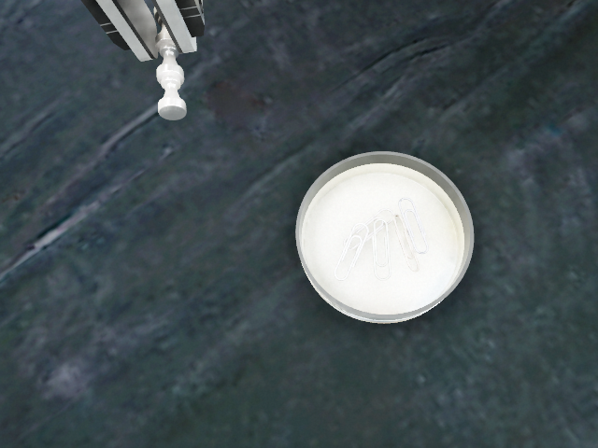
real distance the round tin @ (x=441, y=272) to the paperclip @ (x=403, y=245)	2.1 cm
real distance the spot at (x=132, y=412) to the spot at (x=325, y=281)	10.2 cm
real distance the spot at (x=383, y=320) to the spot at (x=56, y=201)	17.8 cm
